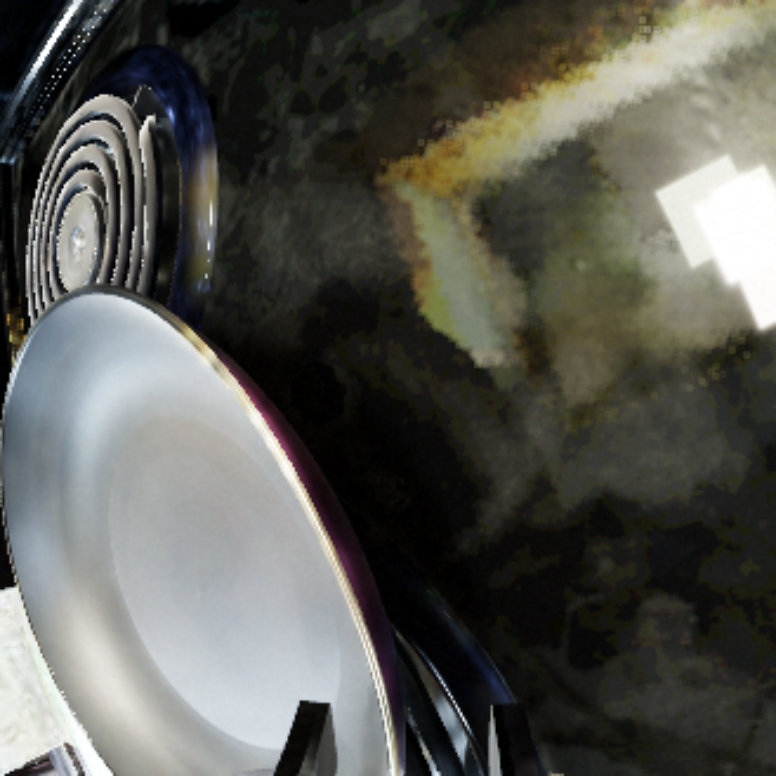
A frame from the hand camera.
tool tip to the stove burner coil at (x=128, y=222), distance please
20.9 cm.
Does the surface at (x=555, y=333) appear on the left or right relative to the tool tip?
Right.
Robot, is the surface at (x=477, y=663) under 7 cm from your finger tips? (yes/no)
Yes.
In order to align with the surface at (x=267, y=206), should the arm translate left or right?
Left.
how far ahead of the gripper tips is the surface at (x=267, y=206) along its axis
7.2 cm.
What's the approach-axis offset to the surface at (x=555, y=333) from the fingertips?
2.1 cm.
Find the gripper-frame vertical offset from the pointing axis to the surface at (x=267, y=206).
13.7 cm up.
